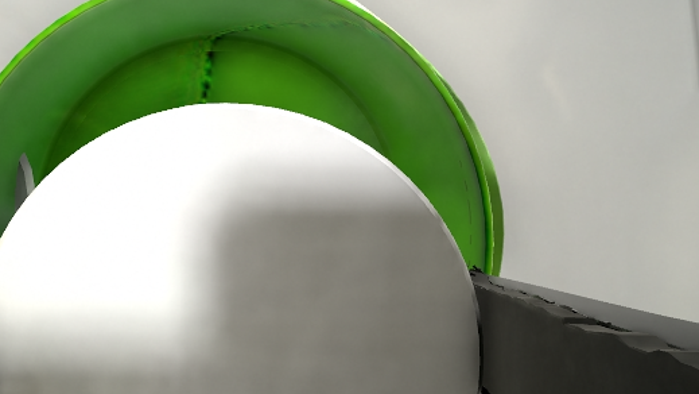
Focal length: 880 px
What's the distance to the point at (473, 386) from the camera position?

roughly 85 millimetres

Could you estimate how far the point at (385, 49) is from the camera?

roughly 167 millimetres

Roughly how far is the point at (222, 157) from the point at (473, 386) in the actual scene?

roughly 32 millimetres

